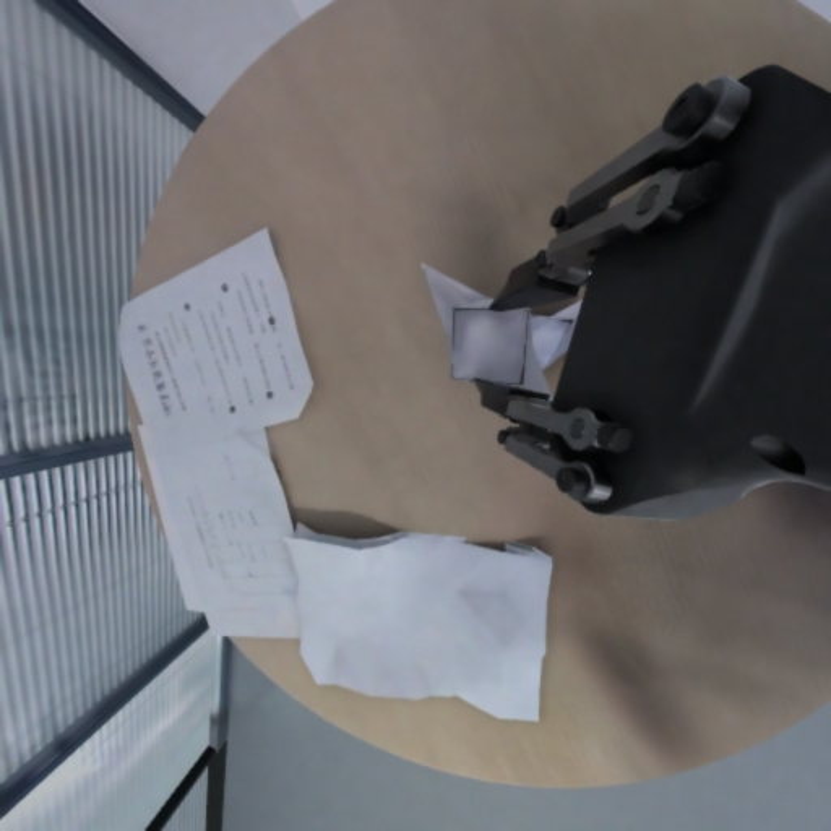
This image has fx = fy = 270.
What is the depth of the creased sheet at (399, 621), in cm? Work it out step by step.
Real size ≈ 29.2 cm
Opposite edges: (298, 612), (544, 636)
Size in the image = √((544 - 298)² + (636 - 612)²) = 247 px
Depth = focal length × real size / size in the image = 270 × 29.2 / 247 = 31.9 cm
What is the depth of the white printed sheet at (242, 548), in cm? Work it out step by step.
Real size ≈ 28.8 cm
Opposite edges: (208, 441), (270, 637)
Size in the image = √((270 - 208)² + (637 - 441)²) = 206 px
Depth = focal length × real size / size in the image = 270 × 28.8 / 206 = 37.7 cm
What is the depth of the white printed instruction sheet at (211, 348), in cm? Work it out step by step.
Real size ≈ 20.5 cm
Opposite edges: (189, 269), (235, 434)
Size in the image = √((235 - 189)² + (434 - 269)²) = 171 px
Depth = focal length × real size / size in the image = 270 × 20.5 / 171 = 32.4 cm
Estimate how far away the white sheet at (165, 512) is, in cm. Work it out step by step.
Real size ≈ 29.5 cm
Opposite edges: (139, 425), (195, 611)
Size in the image = √((195 - 139)² + (611 - 425)²) = 194 px
Depth = focal length × real size / size in the image = 270 × 29.5 / 194 = 41.1 cm
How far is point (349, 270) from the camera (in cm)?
27.5
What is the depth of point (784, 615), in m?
0.224
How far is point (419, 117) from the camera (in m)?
0.238
